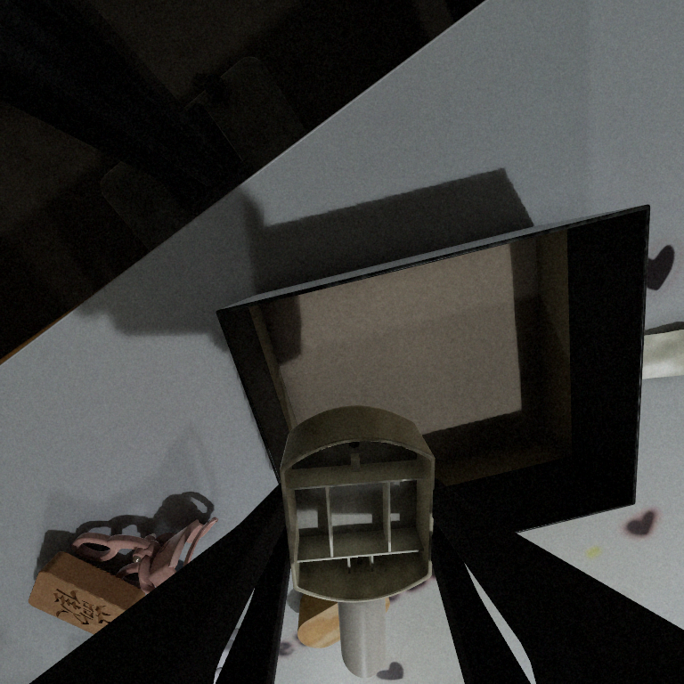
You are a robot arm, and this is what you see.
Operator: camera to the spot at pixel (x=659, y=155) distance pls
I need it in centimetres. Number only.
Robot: 18.2
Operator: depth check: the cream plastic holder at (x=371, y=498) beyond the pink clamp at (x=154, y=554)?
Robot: No
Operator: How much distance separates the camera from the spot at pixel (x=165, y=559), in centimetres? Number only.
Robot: 19.8
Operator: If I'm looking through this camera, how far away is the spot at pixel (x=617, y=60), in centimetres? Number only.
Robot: 16.7
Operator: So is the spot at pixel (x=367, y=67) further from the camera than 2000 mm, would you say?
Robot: No
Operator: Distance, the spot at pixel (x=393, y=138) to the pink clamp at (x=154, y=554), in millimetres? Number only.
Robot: 331
